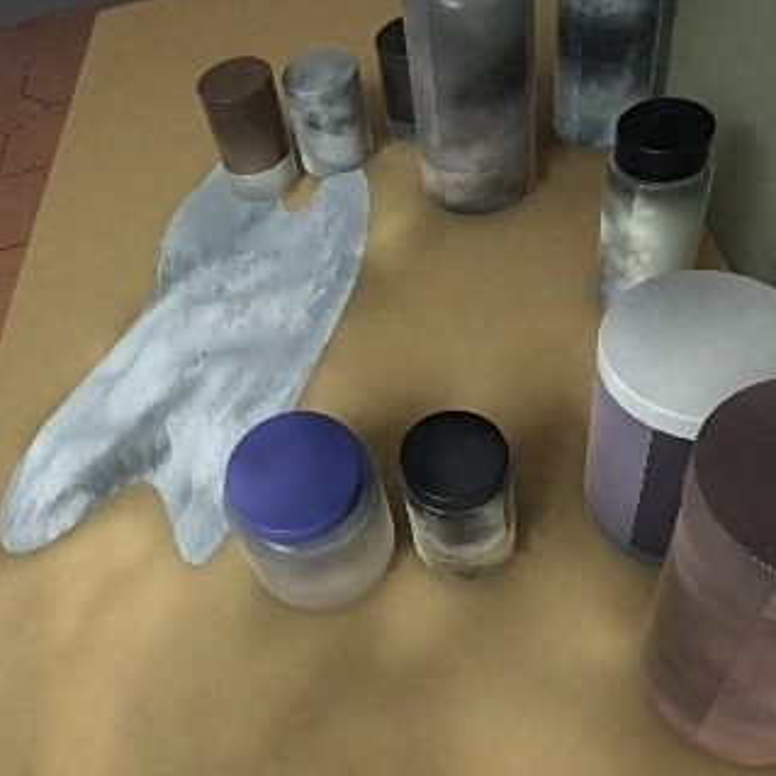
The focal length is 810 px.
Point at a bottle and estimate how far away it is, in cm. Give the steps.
Position in the image: (468, 100)
Opposite edges: (406, 48), (535, 48)
Span in the image = 535 − 406 = 129 px
Real span ≈ 8.2 cm
Distance from the camera = focal length × real span / span in the image = 810 × 8.2 / 129 = 51.5 cm
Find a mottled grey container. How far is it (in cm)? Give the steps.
Position in the image: (334, 137)
Opposite edges: (314, 51), (344, 172)
Span in the image = √((344 − 314)² + (172 − 51)²) = 125 px
Real span ≈ 9.8 cm
Distance from the camera = focal length × real span / span in the image = 810 × 9.8 / 125 = 63.5 cm
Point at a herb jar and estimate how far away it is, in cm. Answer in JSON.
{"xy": [670, 195], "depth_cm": 42.8}
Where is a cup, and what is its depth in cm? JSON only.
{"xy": [757, 541], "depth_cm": 23.5}
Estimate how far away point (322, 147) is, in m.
0.65
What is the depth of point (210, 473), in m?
0.50
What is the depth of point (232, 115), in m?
0.61
